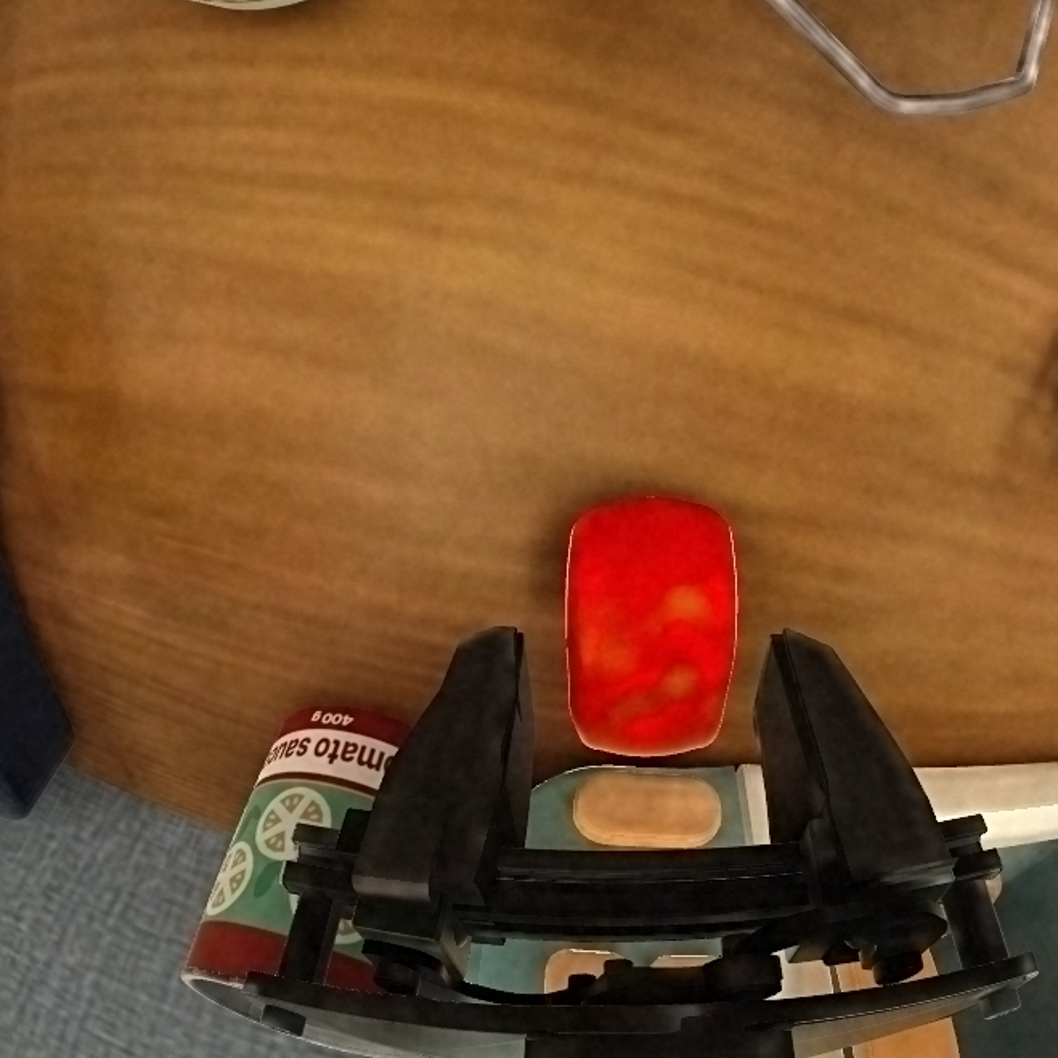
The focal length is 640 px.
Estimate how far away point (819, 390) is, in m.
0.108
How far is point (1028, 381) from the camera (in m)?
0.106
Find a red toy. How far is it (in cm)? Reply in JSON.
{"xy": [654, 551], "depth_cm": 10.1}
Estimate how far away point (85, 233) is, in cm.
8.9
